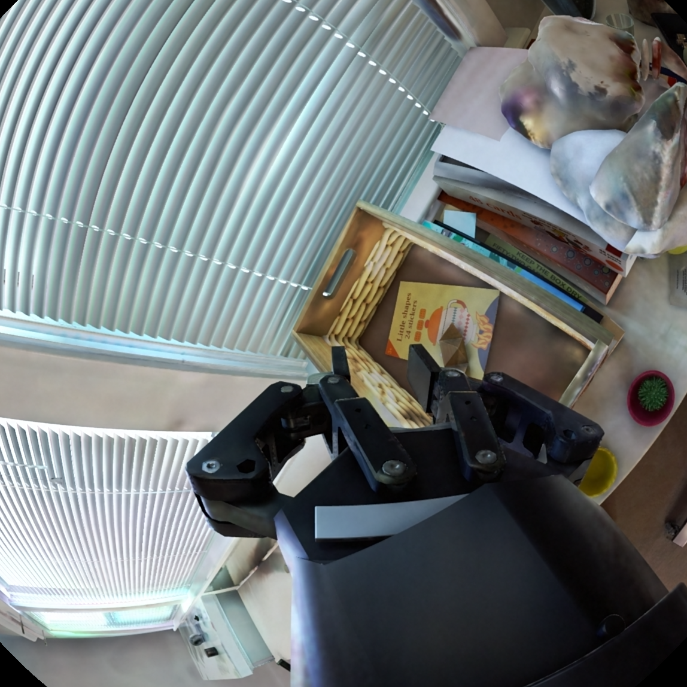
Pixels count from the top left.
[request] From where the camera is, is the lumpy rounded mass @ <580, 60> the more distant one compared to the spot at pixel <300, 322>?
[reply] Nope.
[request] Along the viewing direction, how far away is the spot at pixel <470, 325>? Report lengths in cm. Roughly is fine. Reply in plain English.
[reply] Along the camera's viewing axis, the spot at pixel <470, 325> is 35 centimeters out.
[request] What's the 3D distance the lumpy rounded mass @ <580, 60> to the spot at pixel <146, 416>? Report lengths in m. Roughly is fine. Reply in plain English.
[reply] The real-world distance between the lumpy rounded mass @ <580, 60> and the spot at pixel <146, 416> is approximately 0.67 meters.
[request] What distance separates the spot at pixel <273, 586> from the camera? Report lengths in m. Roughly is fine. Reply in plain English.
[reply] The distance between the lens and the spot at pixel <273, 586> is 1.02 meters.
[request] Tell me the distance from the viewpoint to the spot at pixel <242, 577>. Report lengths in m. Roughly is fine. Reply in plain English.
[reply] The z-distance from the camera to the spot at pixel <242, 577> is 1.14 meters.
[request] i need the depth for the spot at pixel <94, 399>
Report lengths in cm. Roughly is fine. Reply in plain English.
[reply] The spot at pixel <94, 399> appears at a camera distance of 33 centimeters.
